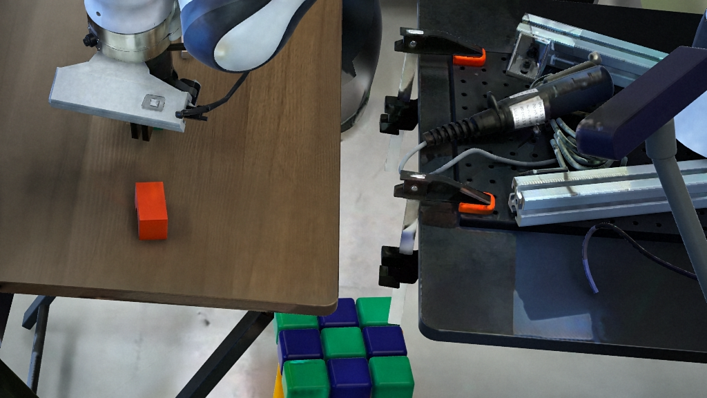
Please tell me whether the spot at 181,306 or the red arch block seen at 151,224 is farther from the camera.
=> the spot at 181,306
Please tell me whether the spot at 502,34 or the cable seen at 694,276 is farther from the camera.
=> the spot at 502,34
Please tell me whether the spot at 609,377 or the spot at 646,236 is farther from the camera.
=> the spot at 609,377
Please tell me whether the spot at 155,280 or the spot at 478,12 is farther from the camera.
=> the spot at 478,12
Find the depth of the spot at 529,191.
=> about 5.8ft
